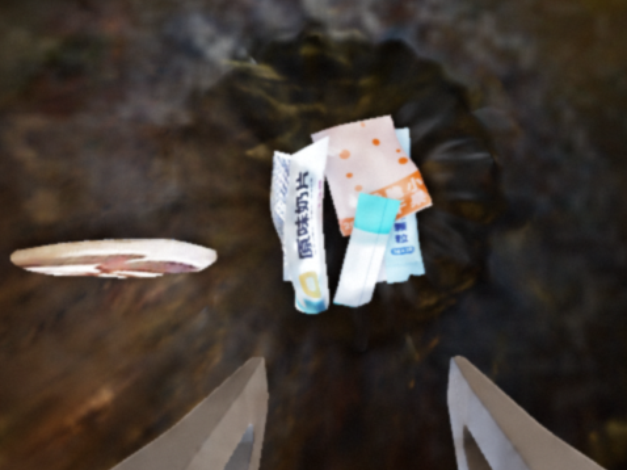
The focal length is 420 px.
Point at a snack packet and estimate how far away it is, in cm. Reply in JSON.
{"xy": [377, 160], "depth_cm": 25.4}
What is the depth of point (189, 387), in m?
0.217
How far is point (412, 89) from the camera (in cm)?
25.7
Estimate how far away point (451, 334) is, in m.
0.255
